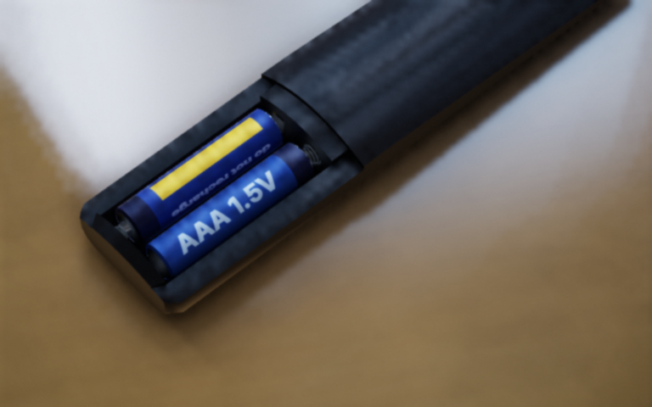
The surface at <207, 69> lies at roughly 49.5 cm from the camera.
As far as I can tell, the surface at <569, 216> is 46.8 cm from the camera.
The surface at <527, 273> appears at a camera distance of 46.0 cm.
The z-distance from the camera to the surface at <336, 363> is 44.7 cm.
As far as I can tell, the surface at <326, 2> is 50.6 cm from the camera.
